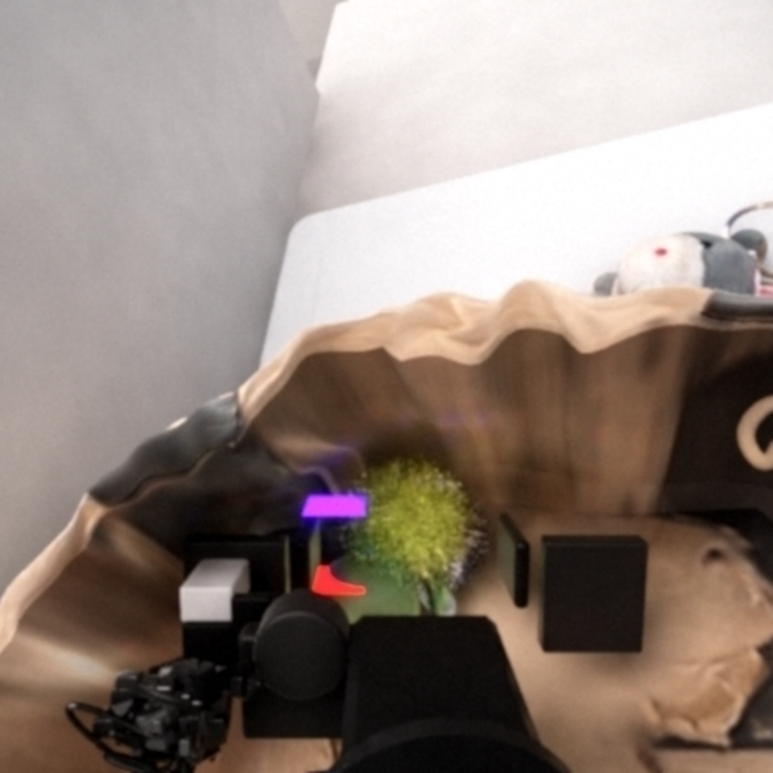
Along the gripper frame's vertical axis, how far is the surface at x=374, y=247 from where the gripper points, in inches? It's 4.4 inches up.
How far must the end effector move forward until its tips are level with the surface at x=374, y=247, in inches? About 5.9 inches along the axis.
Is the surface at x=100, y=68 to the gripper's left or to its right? For the surface at x=100, y=68, it's left.
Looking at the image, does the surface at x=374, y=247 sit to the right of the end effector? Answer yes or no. No.
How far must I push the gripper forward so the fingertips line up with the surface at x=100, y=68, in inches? About 2.3 inches, forward only.
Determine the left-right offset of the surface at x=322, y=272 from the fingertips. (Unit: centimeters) Should be 4.2 centimeters to the left.
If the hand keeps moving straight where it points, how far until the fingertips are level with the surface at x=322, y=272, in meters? Around 0.152 meters to go.
